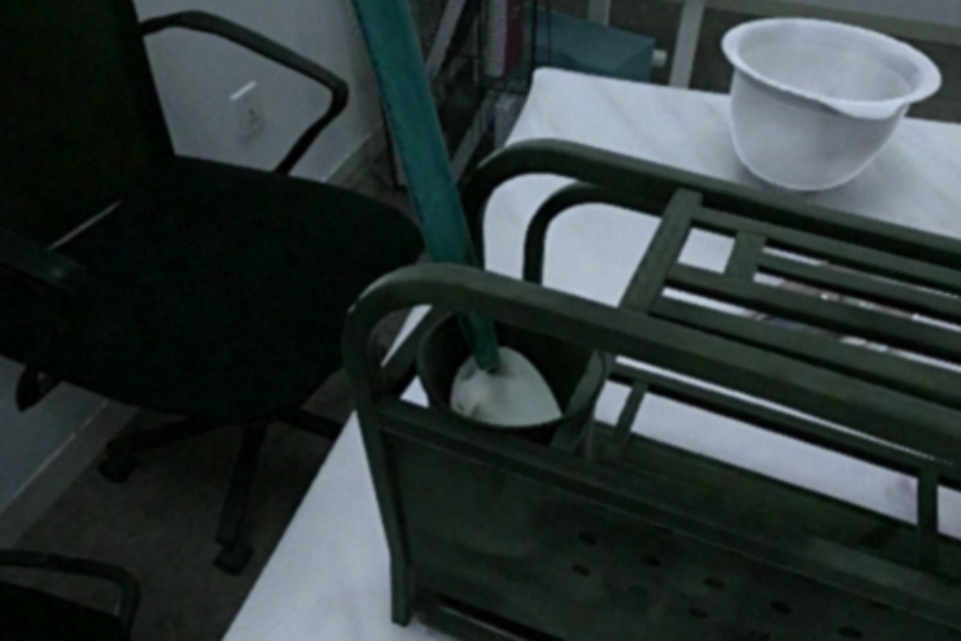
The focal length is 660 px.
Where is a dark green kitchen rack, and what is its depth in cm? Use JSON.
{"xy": [687, 599], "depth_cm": 27.8}
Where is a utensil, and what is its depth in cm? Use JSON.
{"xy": [401, 77], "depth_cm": 24.2}
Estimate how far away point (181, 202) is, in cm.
110.7
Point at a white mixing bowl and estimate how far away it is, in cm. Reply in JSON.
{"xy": [860, 91], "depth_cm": 75.4}
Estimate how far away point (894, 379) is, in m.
0.176
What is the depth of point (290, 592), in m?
0.399
